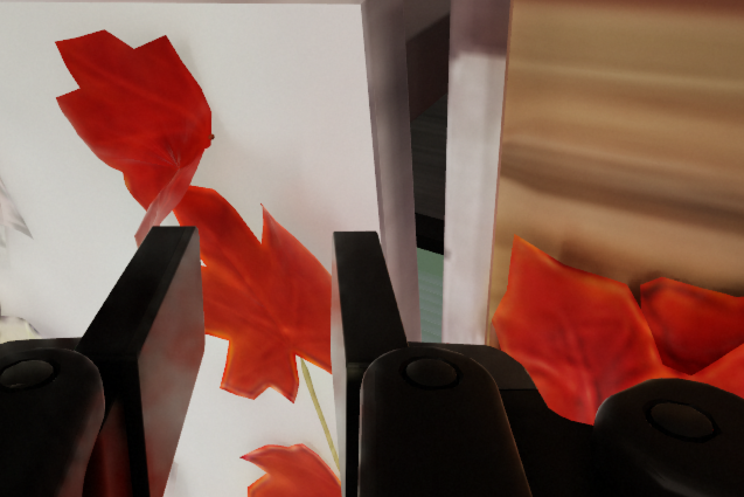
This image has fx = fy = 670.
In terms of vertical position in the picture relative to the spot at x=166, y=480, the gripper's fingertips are further up.
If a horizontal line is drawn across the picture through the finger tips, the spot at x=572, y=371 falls below it.
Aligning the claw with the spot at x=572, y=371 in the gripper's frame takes 77 millimeters right and 53 millimeters down.
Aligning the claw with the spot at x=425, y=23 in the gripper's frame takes 60 millimeters right and 26 millimeters up.
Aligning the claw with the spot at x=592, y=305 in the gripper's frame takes 78 millimeters right and 32 millimeters down.
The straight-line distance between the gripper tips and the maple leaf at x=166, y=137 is 152 millimeters.
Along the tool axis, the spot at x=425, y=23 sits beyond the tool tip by 226 millimeters.
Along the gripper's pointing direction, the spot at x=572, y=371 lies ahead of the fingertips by 60 millimeters.
